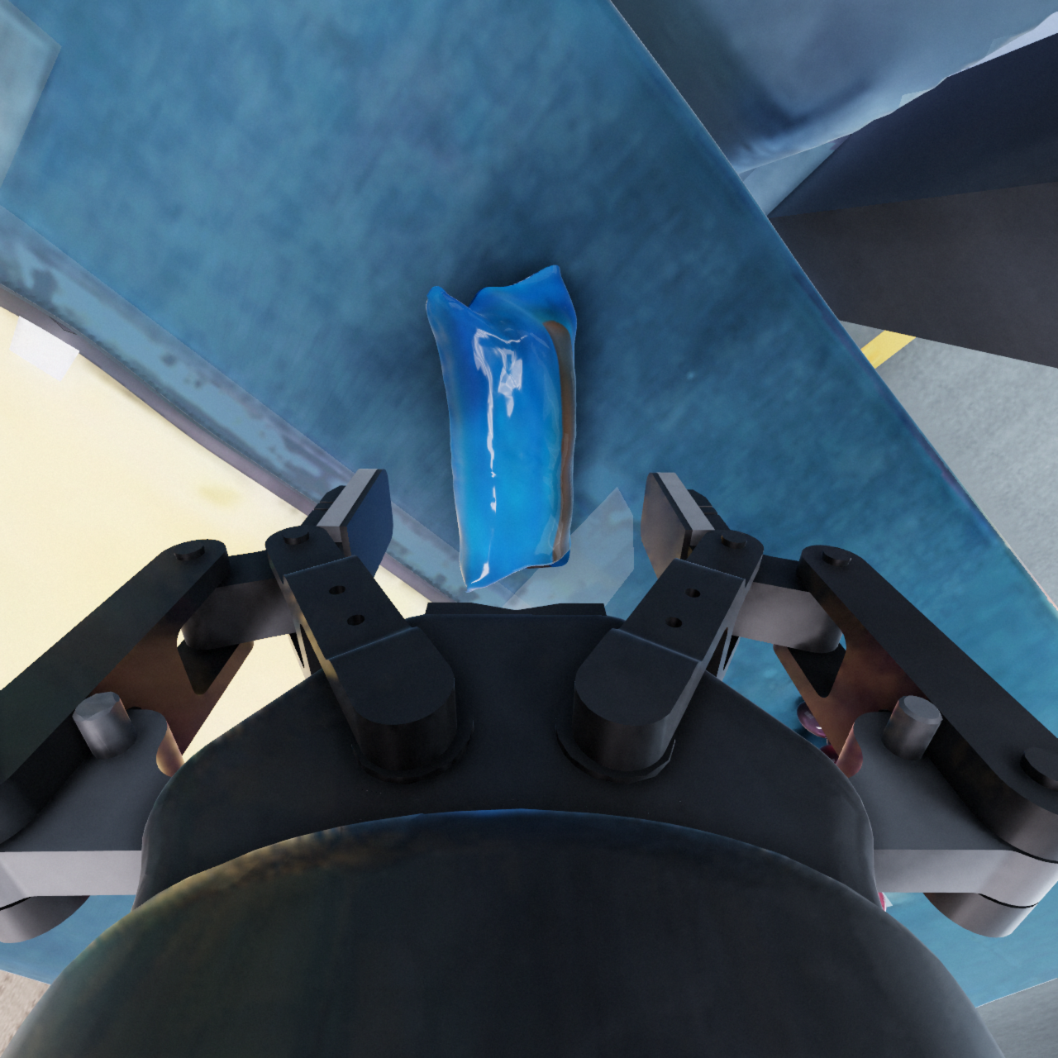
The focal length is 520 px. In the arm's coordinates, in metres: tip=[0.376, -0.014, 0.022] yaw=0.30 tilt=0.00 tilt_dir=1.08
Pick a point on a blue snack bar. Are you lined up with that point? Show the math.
Blue snack bar: pixel (531, 450)
Spot straight below the gripper: (517, 465)
Error right in the image ≈ 0.005 m
Error up in the image ≈ 0.006 m
Image right, in the arm's axes = (cos(yaw), sin(yaw)) = (cos(0.30), sin(0.30)) = (0.955, 0.296)
Image up, in the arm's axes = (-sin(yaw), cos(yaw)) = (-0.296, 0.955)
Move = error right × image right + error up × image up = 0.005 × (0.955, 0.296) + 0.006 × (-0.296, 0.955) = (0.003, 0.007) m
Target = tip + move = (0.376, -0.014) + (0.003, 0.007) = (0.379, -0.007) m
Length of the move = √(0.003² + 0.007²) = 0.008 m
Lined up (within 0.02 m)? 0.008 < 0.02, so yes
